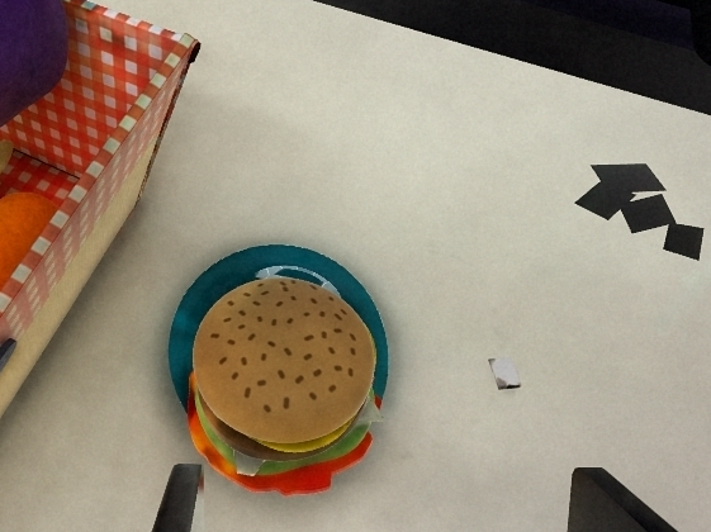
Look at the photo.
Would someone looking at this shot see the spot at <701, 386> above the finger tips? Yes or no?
yes

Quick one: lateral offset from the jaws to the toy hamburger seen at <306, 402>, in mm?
left by 14 mm

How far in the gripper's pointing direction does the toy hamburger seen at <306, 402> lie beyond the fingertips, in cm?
5.0 cm

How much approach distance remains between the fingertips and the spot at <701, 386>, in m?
0.127 m

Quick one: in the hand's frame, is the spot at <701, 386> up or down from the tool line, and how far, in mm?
down by 21 mm

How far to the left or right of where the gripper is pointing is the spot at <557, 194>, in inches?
right by 5.0 in

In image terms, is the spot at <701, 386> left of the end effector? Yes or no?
no

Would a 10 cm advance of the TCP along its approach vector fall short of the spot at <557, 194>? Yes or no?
yes

